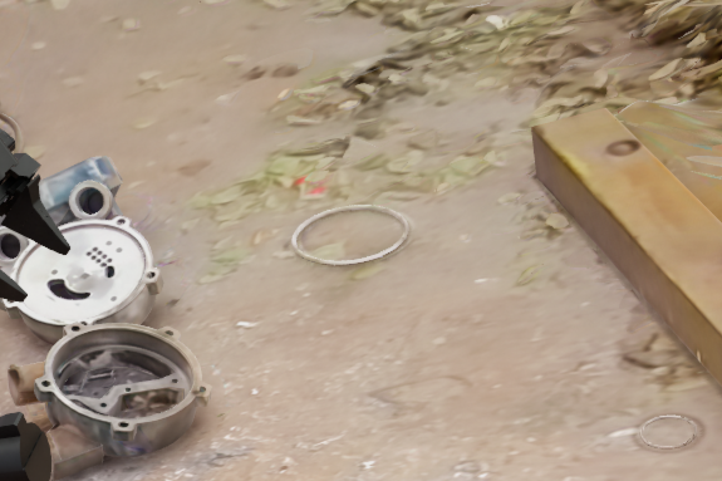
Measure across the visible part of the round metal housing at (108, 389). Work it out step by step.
Physical size ≈ 17.1 cm
Opposite edges: (49, 418), (190, 350)
Size in the image = √((190 − 49)² + (418 − 350)²) = 157 px
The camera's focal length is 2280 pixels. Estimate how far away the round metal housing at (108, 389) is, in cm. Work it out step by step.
Distance = focal length × physical size / size in the image = 2280 × 17.1 / 157 = 248.3 cm
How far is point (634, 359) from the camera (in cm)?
248.2
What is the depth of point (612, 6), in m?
3.273
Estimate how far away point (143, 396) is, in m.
2.455
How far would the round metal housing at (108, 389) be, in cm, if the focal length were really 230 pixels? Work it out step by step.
Distance = focal length × physical size / size in the image = 230 × 17.1 / 157 = 25.1 cm
